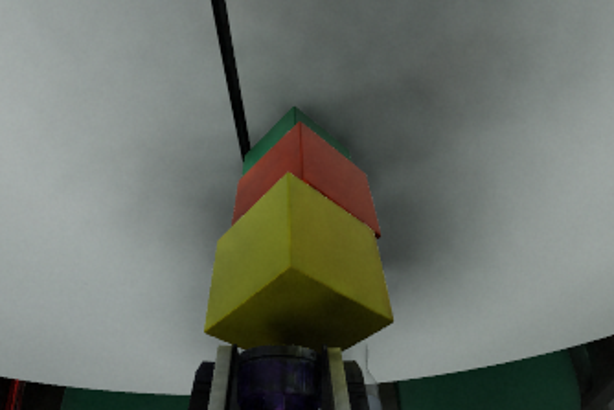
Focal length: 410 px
Prompt: Relative to the gripper, how far over to the left or right is the red block at [311, 151]? Use a full sentence.
Response: The side offset from the fingertips to the red block at [311, 151] works out to 1.4cm to the right.

Prompt: Would the hand remain short of the red block at [311, 151] following a 4cm forward move along its axis?
Response: yes

Prompt: Which vertical way does the arm shift, in its camera's picture, to aim straight at the red block at [311, 151]? Use a full sentence.
Response: As shown by the wrist cam, the gripper reaches the red block at [311, 151] in aim by moving up.

